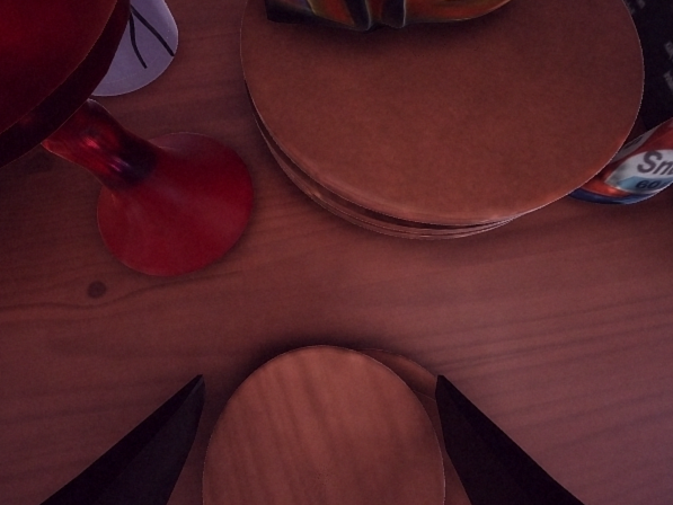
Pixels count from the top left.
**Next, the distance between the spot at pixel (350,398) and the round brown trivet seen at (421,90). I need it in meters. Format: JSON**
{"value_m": 0.133}

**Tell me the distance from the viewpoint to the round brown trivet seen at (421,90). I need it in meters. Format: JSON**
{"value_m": 0.112}

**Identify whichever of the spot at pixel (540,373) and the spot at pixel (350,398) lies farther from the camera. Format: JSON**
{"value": "spot at pixel (540,373)"}

